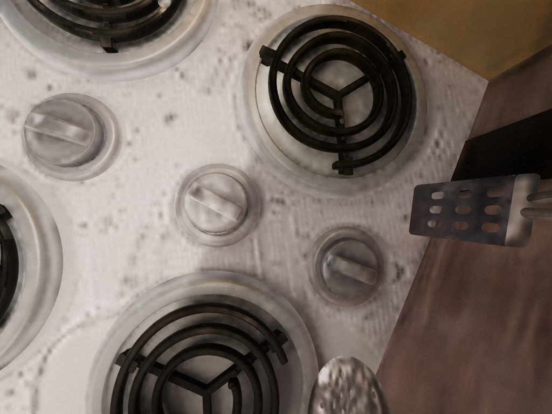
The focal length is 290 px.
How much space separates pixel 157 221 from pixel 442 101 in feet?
0.730

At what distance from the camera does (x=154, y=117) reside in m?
0.182

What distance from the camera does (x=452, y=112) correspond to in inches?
8.55

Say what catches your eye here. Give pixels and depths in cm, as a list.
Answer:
- slotted turner (524, 202): 10.0 cm
- stove knob (57, 132): 15.5 cm
- hanging skimmer (331, 367): 12.8 cm

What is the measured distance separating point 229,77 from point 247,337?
0.541 ft

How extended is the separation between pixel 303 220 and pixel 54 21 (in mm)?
186

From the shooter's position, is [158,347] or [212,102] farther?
[212,102]

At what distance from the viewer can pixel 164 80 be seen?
0.185 m

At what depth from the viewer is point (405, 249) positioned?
202 mm

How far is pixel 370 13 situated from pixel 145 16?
0.157 m

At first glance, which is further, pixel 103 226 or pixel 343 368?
pixel 103 226

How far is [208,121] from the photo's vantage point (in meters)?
0.187

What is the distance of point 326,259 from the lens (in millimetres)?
181

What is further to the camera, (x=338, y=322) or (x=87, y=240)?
(x=338, y=322)

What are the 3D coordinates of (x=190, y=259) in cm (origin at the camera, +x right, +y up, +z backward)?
(-5.4, -3.3, -17.9)

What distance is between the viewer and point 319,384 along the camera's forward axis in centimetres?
13.1

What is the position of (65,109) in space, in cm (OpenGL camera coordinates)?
(-12.1, 5.6, -16.4)

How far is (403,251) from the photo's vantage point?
0.202 m
